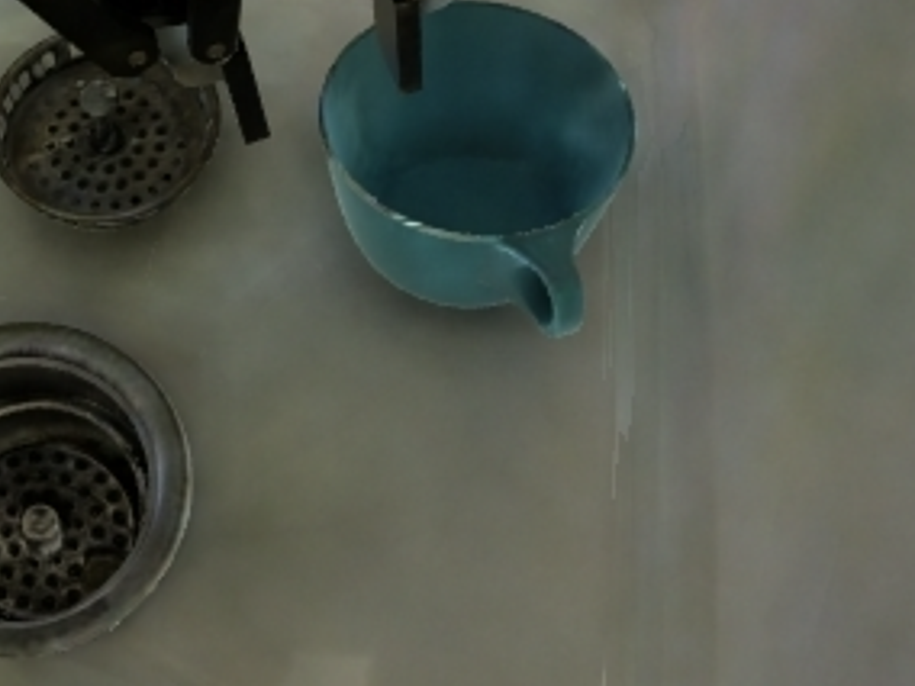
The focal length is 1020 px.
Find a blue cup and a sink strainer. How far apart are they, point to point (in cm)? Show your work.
Blue cup: at (529, 162), depth ≈ 37.3 cm
Sink strainer: at (88, 140), depth ≈ 34.0 cm
Gap in the image plane ≈ 15.7 cm
Depth gap = 37.3 − 34.0 = 3.3 cm
Straight-line distance = √(gap in the image plane² + depth gap²) = √(15.7² + 3.3²) = 16.0 cm
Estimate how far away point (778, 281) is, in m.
0.274
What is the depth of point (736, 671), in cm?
24.8
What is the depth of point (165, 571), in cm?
28.7
